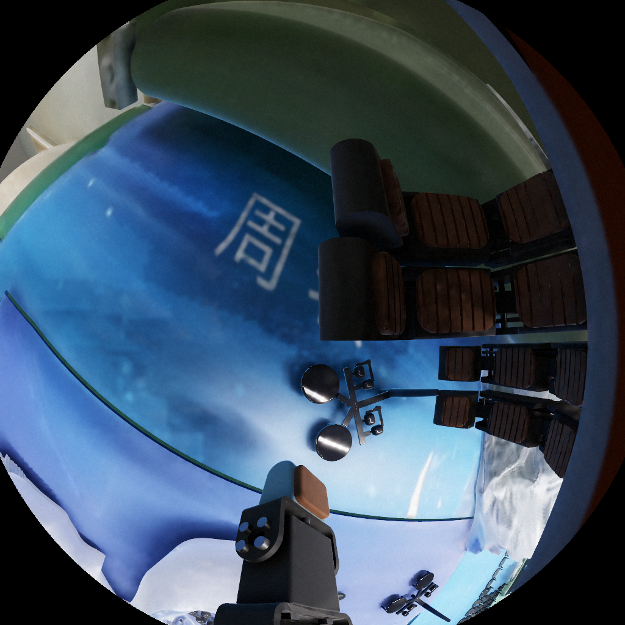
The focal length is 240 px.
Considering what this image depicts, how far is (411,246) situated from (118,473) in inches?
6.87

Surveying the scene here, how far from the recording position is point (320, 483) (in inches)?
3.05

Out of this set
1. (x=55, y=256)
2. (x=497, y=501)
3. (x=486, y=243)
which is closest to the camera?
(x=486, y=243)

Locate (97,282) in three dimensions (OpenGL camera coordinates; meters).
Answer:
(-0.134, 0.019, -0.105)

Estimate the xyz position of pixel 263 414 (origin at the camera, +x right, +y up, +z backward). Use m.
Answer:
(-0.027, -0.057, -0.121)

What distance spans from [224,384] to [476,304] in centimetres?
12.1

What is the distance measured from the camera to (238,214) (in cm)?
15.2

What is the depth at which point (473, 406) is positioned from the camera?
10.2 centimetres

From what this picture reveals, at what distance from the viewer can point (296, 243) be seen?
161 millimetres

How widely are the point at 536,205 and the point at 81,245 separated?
0.762 feet

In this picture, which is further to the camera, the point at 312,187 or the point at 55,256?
the point at 312,187

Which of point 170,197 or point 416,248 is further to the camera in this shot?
point 170,197

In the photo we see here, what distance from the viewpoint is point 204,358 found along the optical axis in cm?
11.9

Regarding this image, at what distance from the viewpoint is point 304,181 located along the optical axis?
0.184m

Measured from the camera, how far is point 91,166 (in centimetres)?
11.7

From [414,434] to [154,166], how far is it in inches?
11.61

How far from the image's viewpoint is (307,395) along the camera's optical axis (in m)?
0.123
